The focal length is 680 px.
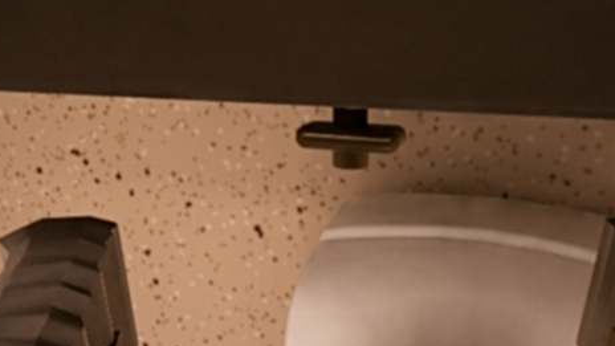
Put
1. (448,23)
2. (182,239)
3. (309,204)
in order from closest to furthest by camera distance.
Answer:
1. (448,23)
2. (309,204)
3. (182,239)

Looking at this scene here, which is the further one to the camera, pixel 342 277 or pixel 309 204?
pixel 309 204

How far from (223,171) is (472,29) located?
911mm

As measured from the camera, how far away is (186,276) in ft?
3.38

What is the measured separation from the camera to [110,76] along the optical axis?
8.3cm

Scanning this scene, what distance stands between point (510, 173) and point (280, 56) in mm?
788

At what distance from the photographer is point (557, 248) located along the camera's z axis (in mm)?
648

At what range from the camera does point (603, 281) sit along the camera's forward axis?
10.0 centimetres

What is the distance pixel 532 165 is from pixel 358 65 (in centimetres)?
78.4

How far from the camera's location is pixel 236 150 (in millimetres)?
952

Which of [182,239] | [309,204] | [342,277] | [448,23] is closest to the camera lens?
[448,23]

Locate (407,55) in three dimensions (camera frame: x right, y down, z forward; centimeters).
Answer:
(1.0, -1.2, 7.0)

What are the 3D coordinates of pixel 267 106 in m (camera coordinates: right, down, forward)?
(-0.054, -0.089, 0.921)

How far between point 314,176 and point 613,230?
81.9 centimetres

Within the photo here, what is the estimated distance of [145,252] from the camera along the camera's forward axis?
3.442ft

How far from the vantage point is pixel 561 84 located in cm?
6.5

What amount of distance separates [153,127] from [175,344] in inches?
13.33

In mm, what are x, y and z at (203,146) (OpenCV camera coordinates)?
(-147, -38, 970)

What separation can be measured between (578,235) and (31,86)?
663 millimetres

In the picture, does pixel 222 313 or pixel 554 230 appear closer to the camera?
pixel 554 230

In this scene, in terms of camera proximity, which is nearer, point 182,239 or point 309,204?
point 309,204

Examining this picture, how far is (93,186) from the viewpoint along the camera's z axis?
1.06 metres

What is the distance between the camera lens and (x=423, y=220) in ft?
2.33
